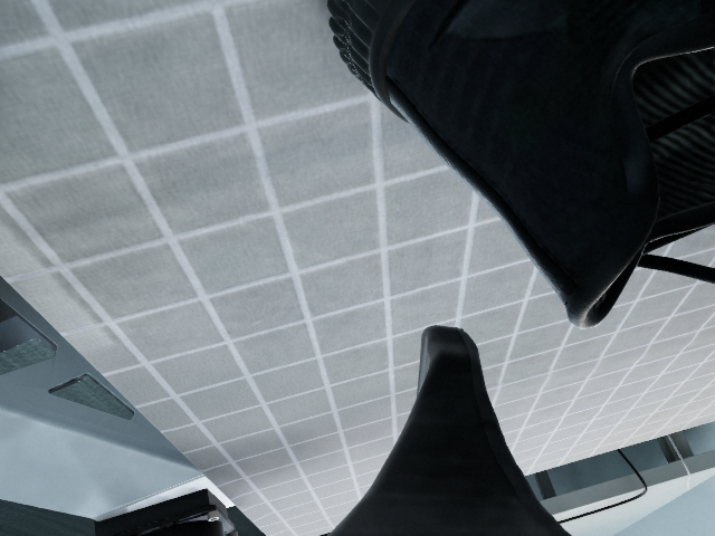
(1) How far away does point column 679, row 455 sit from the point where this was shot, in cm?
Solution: 129.1
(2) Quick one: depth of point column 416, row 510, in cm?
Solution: 6.4
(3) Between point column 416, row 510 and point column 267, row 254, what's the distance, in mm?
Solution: 230
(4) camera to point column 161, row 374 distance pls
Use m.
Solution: 0.359
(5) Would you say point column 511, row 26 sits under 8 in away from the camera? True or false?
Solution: true
